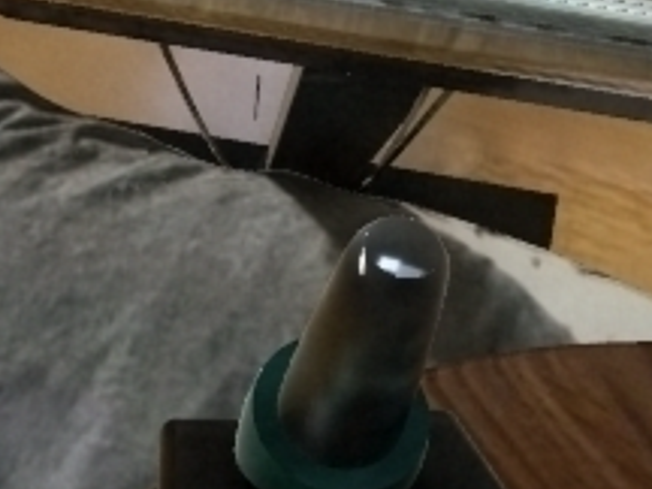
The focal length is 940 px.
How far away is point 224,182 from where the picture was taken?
82.1cm

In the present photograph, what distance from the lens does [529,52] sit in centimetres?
51.4

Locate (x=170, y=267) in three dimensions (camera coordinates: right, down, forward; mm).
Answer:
(-130, 19, 760)

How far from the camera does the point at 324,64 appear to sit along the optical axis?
574 millimetres

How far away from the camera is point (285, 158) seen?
0.876 metres

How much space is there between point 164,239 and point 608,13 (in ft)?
1.329

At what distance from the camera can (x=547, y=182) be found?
1309mm

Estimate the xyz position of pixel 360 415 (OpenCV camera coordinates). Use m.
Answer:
(0.001, 0.009, 0.048)

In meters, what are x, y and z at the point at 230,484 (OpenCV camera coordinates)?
(-0.006, 0.014, 0.056)

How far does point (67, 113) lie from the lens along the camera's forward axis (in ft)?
2.714

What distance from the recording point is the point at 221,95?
4.150 ft

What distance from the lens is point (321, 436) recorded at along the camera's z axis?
5.0 centimetres

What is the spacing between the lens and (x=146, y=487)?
27.39 inches
